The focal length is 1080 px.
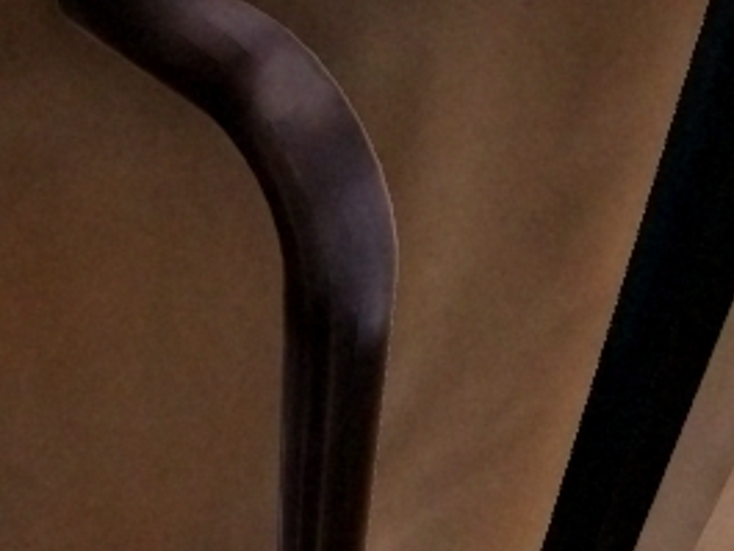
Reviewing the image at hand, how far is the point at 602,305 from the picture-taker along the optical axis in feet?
0.65

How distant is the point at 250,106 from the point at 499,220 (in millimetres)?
87

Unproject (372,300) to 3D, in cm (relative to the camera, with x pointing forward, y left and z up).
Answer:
(7.3, 0.0, -0.2)

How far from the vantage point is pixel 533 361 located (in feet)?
0.61

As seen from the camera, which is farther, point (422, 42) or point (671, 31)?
point (671, 31)

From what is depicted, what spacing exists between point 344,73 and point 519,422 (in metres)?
0.10

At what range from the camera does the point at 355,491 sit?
0.281ft

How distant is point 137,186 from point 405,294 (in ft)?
0.18

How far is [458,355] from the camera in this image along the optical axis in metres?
0.16

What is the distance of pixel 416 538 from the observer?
190mm

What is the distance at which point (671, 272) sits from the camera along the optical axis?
18.41 inches

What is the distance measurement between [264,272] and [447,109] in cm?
3.0

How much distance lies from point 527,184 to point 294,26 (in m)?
0.06

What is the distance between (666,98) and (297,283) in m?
0.11

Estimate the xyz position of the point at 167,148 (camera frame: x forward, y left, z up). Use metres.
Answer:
(0.096, 0.018, 0.012)

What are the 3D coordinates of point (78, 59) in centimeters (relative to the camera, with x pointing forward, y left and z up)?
(8.4, 2.3, 1.7)

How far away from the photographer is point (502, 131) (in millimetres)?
139

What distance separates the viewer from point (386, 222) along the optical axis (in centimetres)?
7.1

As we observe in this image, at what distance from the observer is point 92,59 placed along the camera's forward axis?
0.09 m
